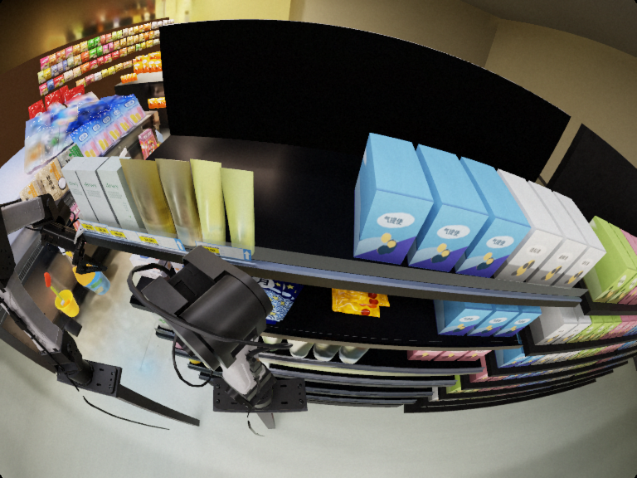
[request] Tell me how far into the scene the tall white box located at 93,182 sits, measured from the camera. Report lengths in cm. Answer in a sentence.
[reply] Relative to the camera, the tall white box located at 93,182 sits at a depth of 34.9cm.
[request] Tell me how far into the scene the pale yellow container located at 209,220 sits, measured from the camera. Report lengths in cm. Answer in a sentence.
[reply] Relative to the camera, the pale yellow container located at 209,220 sits at a depth of 40.2cm.
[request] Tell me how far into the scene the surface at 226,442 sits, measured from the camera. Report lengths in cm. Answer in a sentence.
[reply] Relative to the camera, the surface at 226,442 sits at a depth of 122.1cm.
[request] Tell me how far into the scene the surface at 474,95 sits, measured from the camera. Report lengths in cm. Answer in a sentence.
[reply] Relative to the camera, the surface at 474,95 sits at a depth of 56.2cm.
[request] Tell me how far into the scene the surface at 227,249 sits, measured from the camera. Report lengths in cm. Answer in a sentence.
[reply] Relative to the camera, the surface at 227,249 sits at a depth of 41.9cm.
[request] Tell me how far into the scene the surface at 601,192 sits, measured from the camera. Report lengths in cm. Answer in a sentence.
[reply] Relative to the camera, the surface at 601,192 sits at a depth of 62.9cm.
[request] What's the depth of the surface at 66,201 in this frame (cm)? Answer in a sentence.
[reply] The distance between the lens and the surface at 66,201 is 128.3cm.
